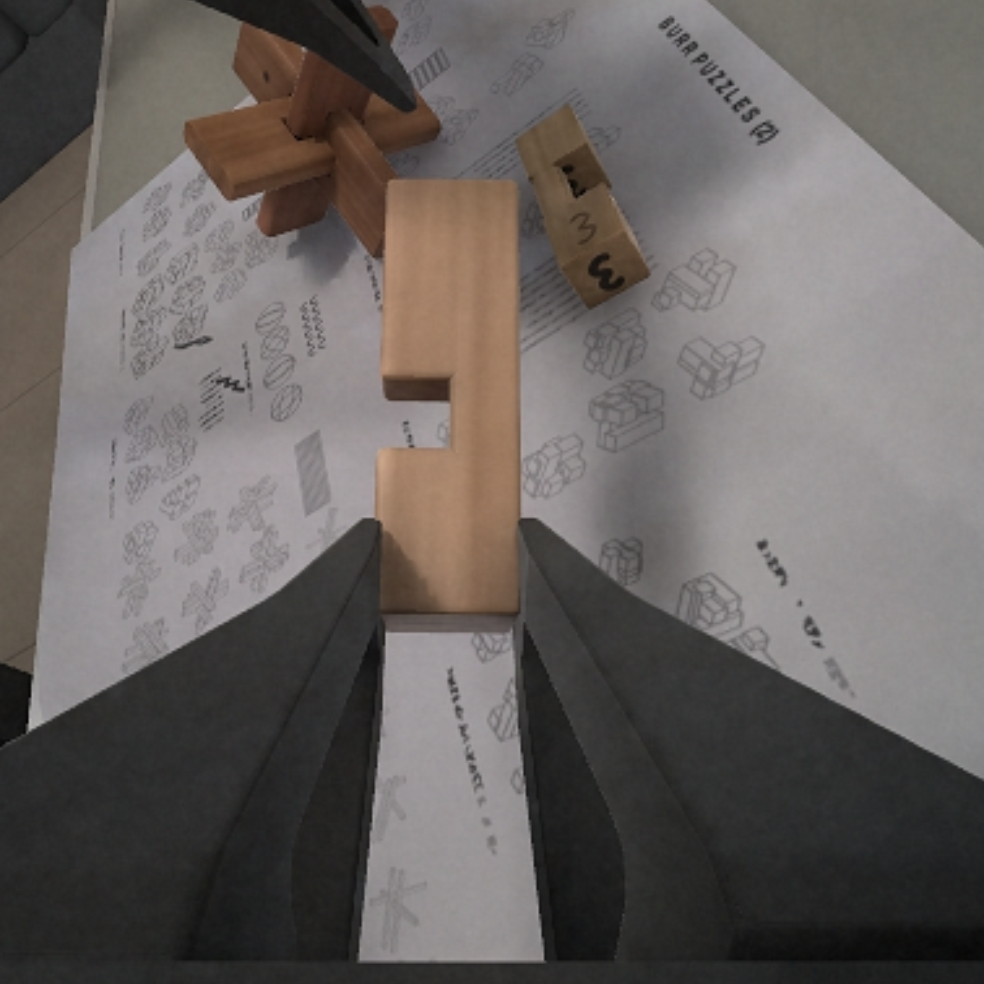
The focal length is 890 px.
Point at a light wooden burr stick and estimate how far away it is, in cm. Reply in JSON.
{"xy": [464, 321], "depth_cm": 11.9}
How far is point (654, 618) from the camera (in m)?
0.075
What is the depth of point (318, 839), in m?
0.094
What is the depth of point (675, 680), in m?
0.062
